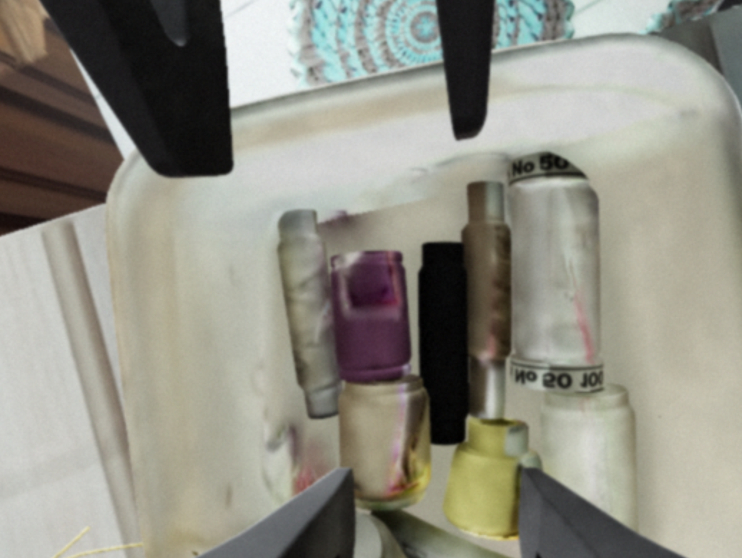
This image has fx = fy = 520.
the large white thread spool seen at (572, 327) span ... 1.9 inches
the purple thread spool seen at (380, 330) longest visible dimension ... 1.1 inches
the purple thread spool seen at (380, 330) width estimate ... 0.7 inches
the large white thread spool seen at (572, 327) span across ... 0.7 inches
